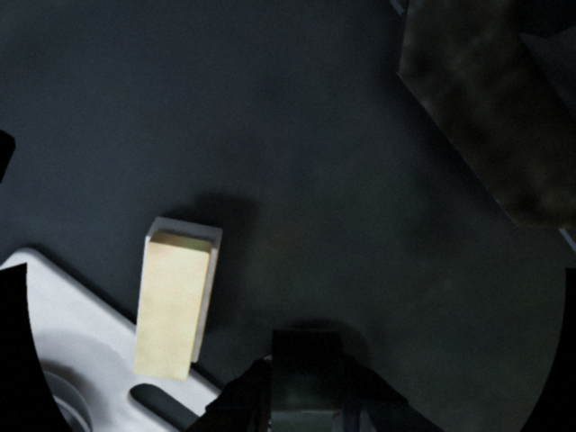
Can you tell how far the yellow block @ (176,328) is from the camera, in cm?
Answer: It's 22 cm away.
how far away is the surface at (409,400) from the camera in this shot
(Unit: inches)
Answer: The depth is 11 in.
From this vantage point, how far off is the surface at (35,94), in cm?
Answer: Roughly 21 cm.
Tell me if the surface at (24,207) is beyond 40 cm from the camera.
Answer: no
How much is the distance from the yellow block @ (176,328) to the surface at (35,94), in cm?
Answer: Roughly 12 cm.
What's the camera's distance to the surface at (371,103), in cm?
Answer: Estimated at 21 cm.
